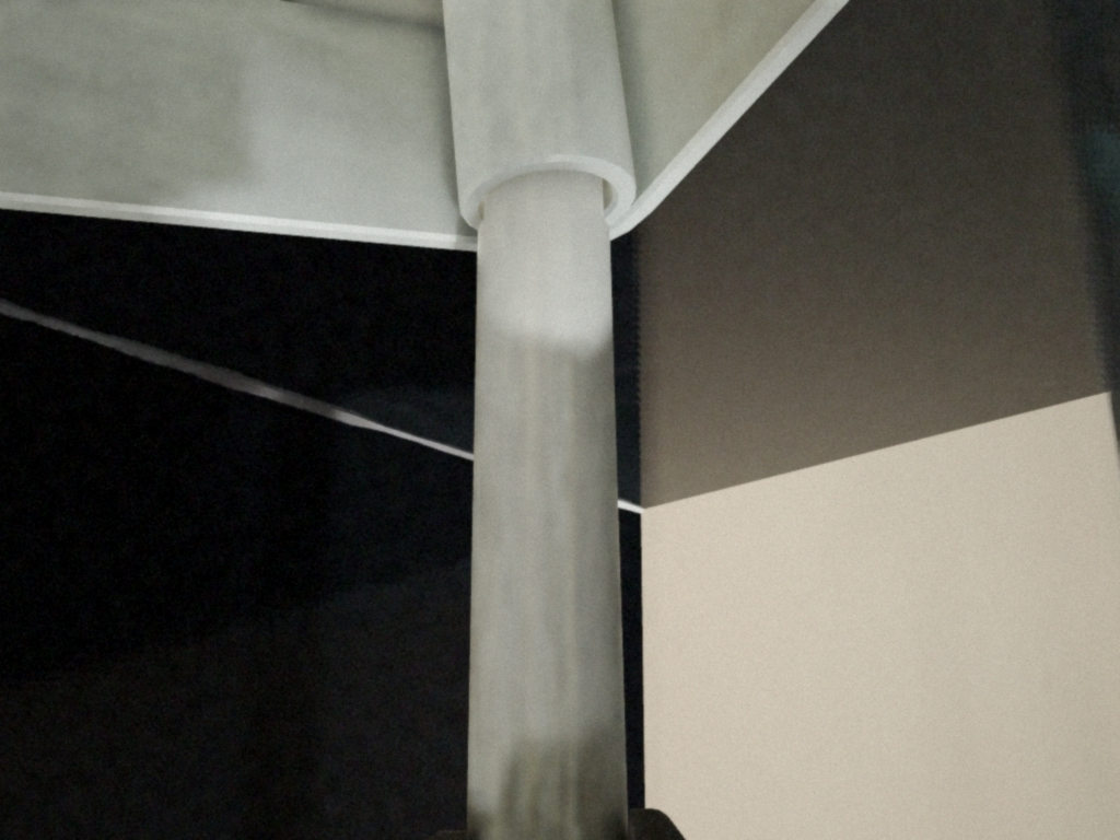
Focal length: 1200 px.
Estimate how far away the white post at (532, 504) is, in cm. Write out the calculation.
Real size ~ 1.4 cm
Edges: (472, 504), (617, 504)
Size in pixels = 617 - 472 = 145 px
Distance from the camera = focal length * real size / size in pixels = 1200 * 1.4 / 145 = 11.6 cm
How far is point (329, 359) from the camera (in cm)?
26.5
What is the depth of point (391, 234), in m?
0.134
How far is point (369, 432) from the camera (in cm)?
30.2
